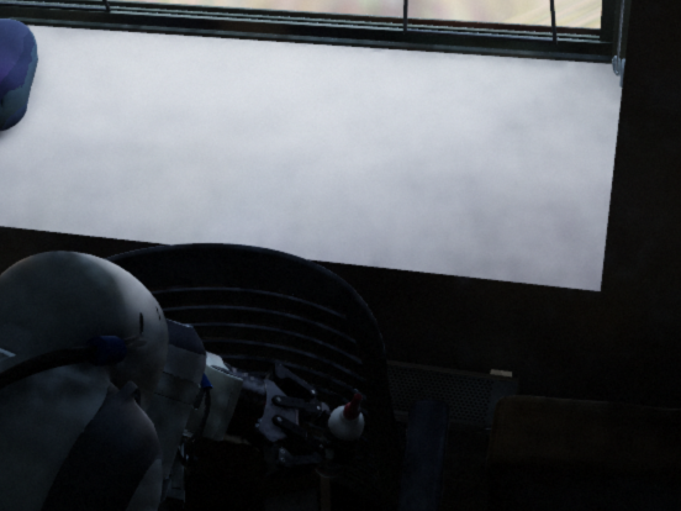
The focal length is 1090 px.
At what distance from the camera does the white bottle at (344, 437) appear? (Unit: feet) Round it. Answer in a sentence. The z-distance from the camera to the white bottle at (344, 437) is 4 ft.
Taking depth into account, what's the distance between the white bottle at (344, 437) and the spot at (521, 404)? (Unit: feet) Round it. Answer in a sentence. distance from the white bottle at (344, 437) to the spot at (521, 404) is roughly 1 ft
Between the spot at (42, 204) and the spot at (423, 438), what's closest to the camera? Answer in a sentence. Comparing the spot at (42, 204) with the spot at (423, 438), the nearer to the camera is the spot at (423, 438).
